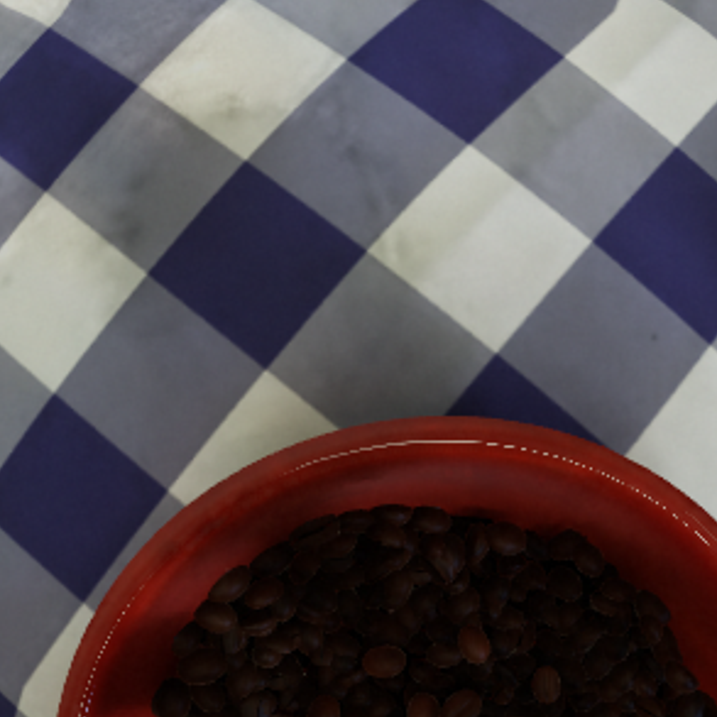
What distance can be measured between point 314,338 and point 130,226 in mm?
61

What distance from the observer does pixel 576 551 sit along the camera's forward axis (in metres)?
0.165

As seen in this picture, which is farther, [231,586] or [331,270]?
[331,270]

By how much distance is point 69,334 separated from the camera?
0.204 meters

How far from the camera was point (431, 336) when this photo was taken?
0.199m

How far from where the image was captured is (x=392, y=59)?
0.211m

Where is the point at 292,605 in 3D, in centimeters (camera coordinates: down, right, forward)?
(5.5, -1.5, 16.7)

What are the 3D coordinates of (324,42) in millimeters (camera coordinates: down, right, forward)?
(-92, -10, 212)

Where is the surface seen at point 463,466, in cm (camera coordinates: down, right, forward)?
(2.1, 2.0, 14.6)

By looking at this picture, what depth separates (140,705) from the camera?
0.156 m

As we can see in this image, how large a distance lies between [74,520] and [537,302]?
13.6 cm

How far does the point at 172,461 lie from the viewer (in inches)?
7.77

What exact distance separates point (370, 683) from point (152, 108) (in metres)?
0.169

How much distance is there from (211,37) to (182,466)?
0.407 ft

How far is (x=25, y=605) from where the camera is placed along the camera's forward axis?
0.194 m

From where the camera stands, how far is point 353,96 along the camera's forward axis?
209 mm

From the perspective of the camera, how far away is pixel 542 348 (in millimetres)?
197

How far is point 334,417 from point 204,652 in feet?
0.221

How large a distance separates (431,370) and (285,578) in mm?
65
